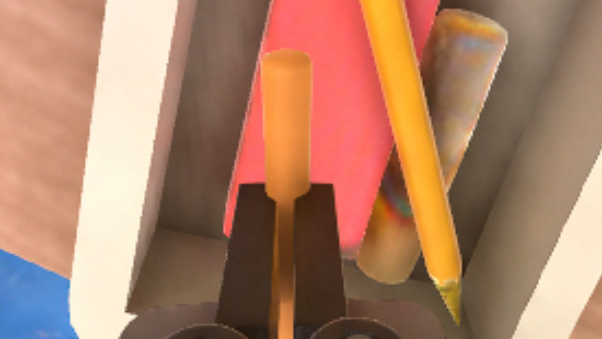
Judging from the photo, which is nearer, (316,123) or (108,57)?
(108,57)

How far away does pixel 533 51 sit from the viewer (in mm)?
160

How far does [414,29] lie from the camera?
13.9 centimetres

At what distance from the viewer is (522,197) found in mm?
165

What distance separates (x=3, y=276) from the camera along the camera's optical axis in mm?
450

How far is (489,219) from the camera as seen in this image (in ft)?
0.596

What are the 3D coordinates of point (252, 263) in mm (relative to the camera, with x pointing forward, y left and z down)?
(94, 7, 13)

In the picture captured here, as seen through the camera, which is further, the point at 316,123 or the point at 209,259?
the point at 209,259

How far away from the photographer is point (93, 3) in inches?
6.34

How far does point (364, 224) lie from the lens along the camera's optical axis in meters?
0.161

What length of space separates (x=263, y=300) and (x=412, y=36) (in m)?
0.075

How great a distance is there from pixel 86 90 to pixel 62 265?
57 millimetres

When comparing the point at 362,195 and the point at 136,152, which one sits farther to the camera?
the point at 362,195

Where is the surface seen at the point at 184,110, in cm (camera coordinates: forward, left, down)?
(16.8, 2.9, -1.5)

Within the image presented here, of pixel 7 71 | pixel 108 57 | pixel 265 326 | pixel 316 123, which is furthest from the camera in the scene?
pixel 7 71

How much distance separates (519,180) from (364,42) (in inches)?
2.29

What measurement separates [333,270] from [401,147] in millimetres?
59

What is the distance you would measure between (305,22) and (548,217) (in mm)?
69

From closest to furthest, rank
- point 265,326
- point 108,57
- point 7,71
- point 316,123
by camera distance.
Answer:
point 265,326, point 108,57, point 316,123, point 7,71

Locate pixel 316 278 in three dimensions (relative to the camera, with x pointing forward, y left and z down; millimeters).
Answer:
(90, -2, 15)

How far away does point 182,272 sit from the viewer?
170mm

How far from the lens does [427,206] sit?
151 millimetres

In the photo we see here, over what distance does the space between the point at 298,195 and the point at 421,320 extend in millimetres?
31
